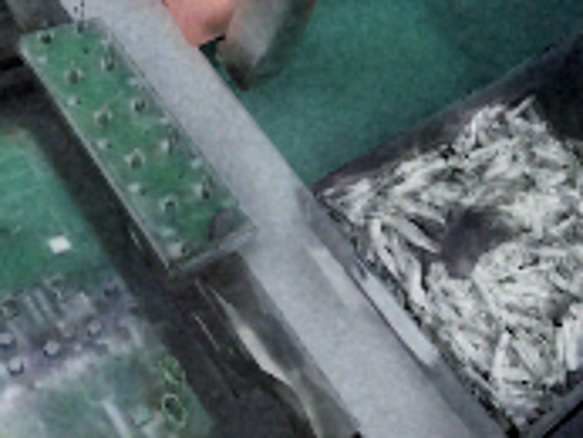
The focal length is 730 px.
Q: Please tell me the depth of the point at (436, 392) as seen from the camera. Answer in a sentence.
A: The point at (436, 392) lies at roughly 36.9 cm from the camera.
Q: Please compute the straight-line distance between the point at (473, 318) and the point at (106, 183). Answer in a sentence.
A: A straight line from the point at (473, 318) to the point at (106, 183) would be 19.8 cm long.
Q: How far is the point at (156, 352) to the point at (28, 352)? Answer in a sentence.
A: In the real scene, the point at (156, 352) and the point at (28, 352) are separated by 5.6 cm, point to point.
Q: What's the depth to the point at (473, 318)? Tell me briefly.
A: The camera depth at the point at (473, 318) is 36.8 cm.
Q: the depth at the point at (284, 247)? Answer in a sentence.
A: Along the camera's viewing axis, the point at (284, 247) is 40.0 cm out.
